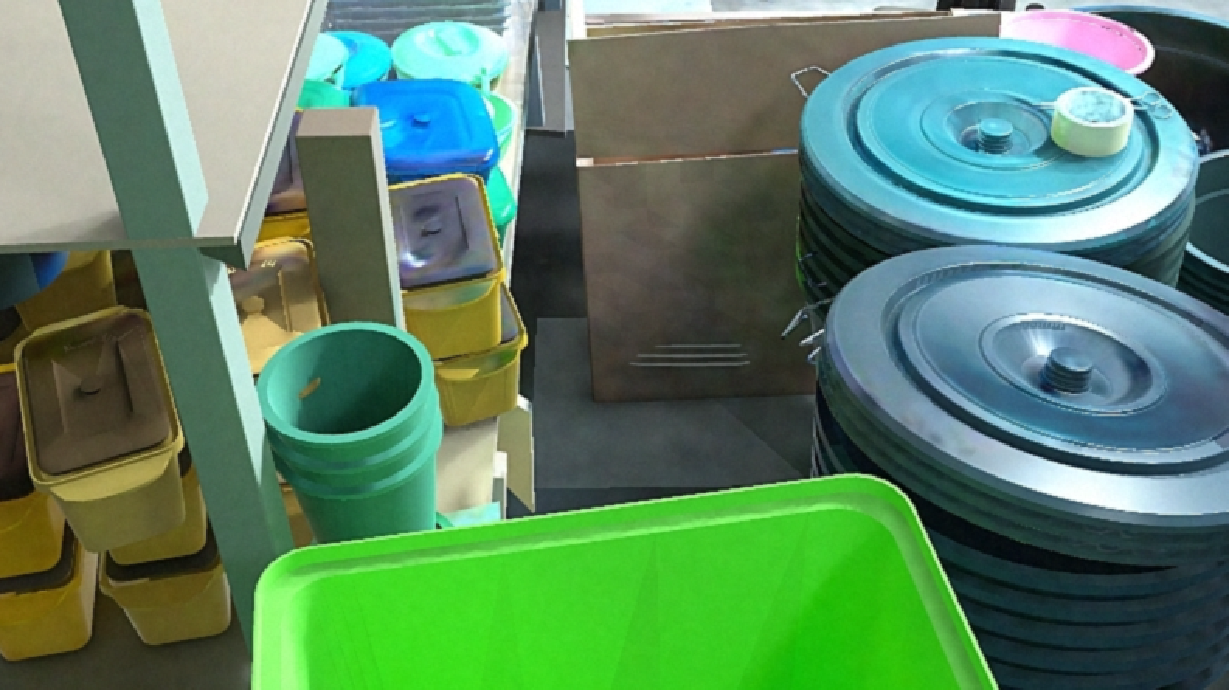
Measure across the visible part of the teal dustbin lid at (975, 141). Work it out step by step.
Actual size ~ 50.7 cm
Endpoints: (799, 129), (1199, 158)
Apparent size = sqrt((1199 - 799)**2 + (158 - 129)**2) = 401 px
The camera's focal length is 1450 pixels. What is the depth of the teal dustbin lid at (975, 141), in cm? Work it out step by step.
Depth = focal length * actual size / apparent size = 1450 * 50.7 / 401 = 183.3 cm
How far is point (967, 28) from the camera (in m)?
2.20
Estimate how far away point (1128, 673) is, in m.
1.50
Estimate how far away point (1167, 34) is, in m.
2.63
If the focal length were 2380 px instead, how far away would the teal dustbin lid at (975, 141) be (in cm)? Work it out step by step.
Depth = focal length * actual size / apparent size = 2380 * 50.7 / 401 = 300.9 cm
